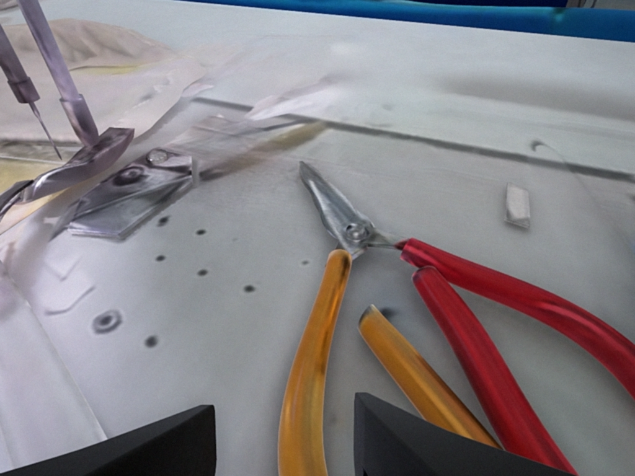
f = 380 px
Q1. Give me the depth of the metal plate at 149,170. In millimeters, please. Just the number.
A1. 181

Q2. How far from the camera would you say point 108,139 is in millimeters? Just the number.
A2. 187

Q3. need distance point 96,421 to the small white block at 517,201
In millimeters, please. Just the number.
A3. 167

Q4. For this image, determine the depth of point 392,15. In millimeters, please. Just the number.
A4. 567

